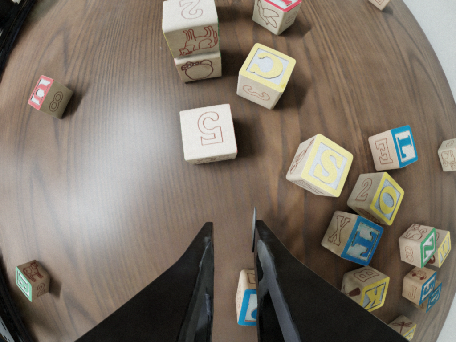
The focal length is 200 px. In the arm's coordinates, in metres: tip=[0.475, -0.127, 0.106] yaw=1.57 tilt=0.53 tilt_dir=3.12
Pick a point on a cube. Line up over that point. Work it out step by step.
Cube: pixel (372, 193)
Spot straight below the gripper: (231, 215)
Error right in the picture: about 0.097 m
Error up in the picture: about 0.014 m
Picture right, in the arm's axes = (cos(yaw), sin(yaw)) = (cos(1.57), sin(1.57)) = (0.001, 1.000)
Picture up, in the arm's axes = (-sin(yaw), cos(yaw)) = (-1.000, 0.001)
Move = error right * picture right + error up * picture up = 0.097 * (0.001, 1.000) + 0.014 * (-1.000, 0.001) = (-0.014, 0.097) m
New position = tip + move = (0.475, -0.127) + (-0.014, 0.097) = (0.461, -0.030) m
Length of the move = sqrt((-0.014)^2 + 0.097^2) = 0.098 m
Lined up before the move (within 0.02 m)? 0.098 >= 0.02, so no
